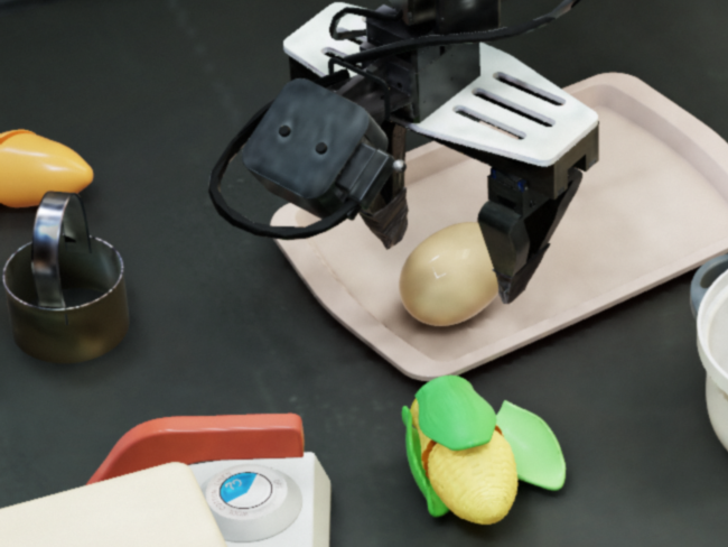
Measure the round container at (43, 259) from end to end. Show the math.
Real size ≈ 8.2 cm
Endpoints: (49, 190), (77, 361)
Size in the image = √((77 − 49)² + (361 − 190)²) = 173 px
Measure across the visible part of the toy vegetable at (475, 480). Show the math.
Real size ≈ 3.7 cm
Endpoints: (434, 489), (517, 472)
Size in the image = √((517 − 434)² + (489 − 472)²) = 85 px
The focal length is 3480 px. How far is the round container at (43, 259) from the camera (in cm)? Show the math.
Distance = focal length × real size ÷ size in the image = 3480 × 8.2 ÷ 173 = 164.9 cm
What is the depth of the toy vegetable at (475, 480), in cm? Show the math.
Distance = focal length × real size ÷ size in the image = 3480 × 3.7 ÷ 85 = 151.5 cm
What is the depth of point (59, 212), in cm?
159.2
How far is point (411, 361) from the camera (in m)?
1.601
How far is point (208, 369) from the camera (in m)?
1.618
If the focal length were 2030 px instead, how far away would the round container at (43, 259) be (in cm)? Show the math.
Distance = focal length × real size ÷ size in the image = 2030 × 8.2 ÷ 173 = 96.2 cm
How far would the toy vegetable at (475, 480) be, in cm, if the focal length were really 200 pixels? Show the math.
Distance = focal length × real size ÷ size in the image = 200 × 3.7 ÷ 85 = 8.7 cm
